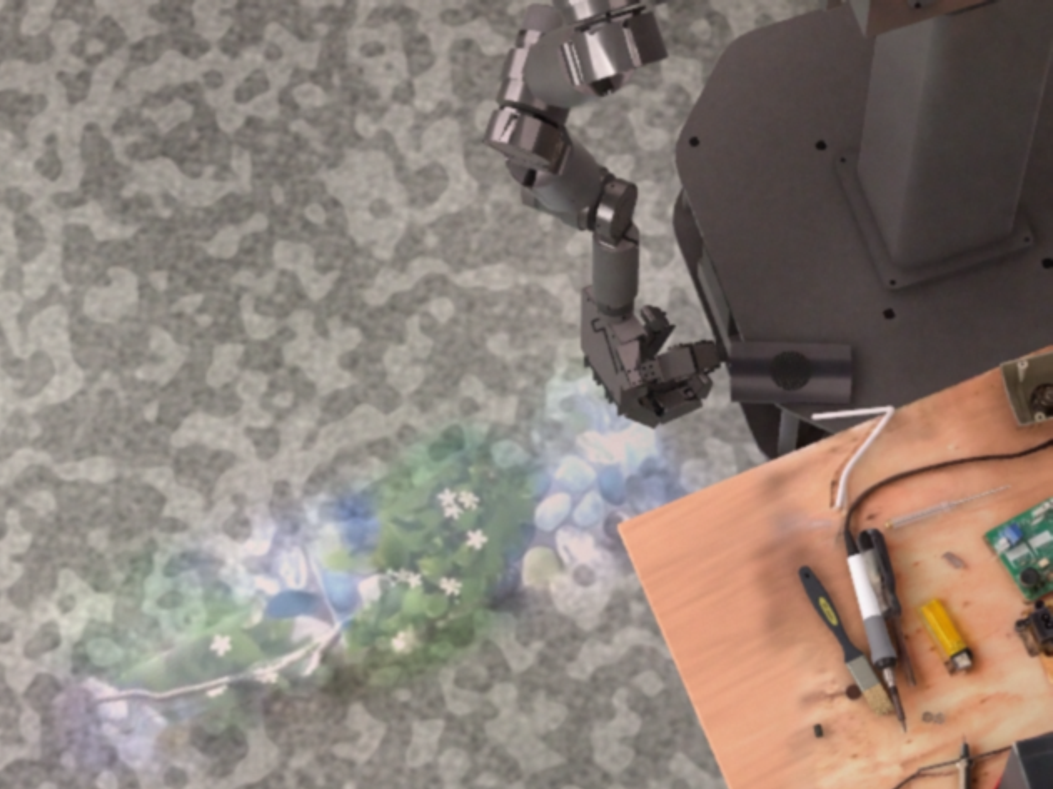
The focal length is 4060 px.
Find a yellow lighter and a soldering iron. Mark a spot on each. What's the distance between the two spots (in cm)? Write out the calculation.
Yellow lighter: at (935, 618), depth ≈ 401.9 cm
Soldering iron: at (873, 619), depth ≈ 400.5 cm
Difference in the image plane ≈ 6.3 cm
Depth difference = 401.9 − 400.5 = 1.4 cm
Total distance = √(difference in the image plane² + depth difference²) = √(6.3² + 1.4²) = 6.5 cm
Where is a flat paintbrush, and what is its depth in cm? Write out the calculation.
Position in the image: (858, 664)
Edges: (801, 567), (886, 713)
Apparent span = √((886 − 801)² + (713 − 567)²) = 169 px
Actual span ≈ 17.0 cm
Distance = focal length × actual span / apparent span = 4060 × 17.0 / 169 = 408.4 cm
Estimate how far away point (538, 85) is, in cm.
394.7
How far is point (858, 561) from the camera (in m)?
4.03
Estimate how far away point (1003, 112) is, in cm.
420.1
